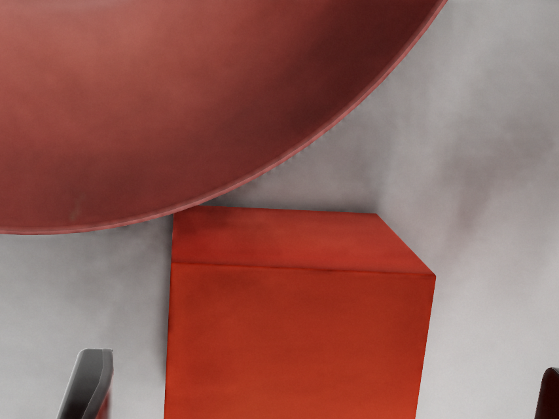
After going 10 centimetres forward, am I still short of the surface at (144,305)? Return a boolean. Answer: false
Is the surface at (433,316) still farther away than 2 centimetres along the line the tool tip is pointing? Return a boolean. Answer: true
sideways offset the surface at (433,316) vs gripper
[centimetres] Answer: right by 3.9 centimetres
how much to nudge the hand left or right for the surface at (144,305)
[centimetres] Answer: left by 4.1 centimetres
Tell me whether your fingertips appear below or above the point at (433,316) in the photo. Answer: below
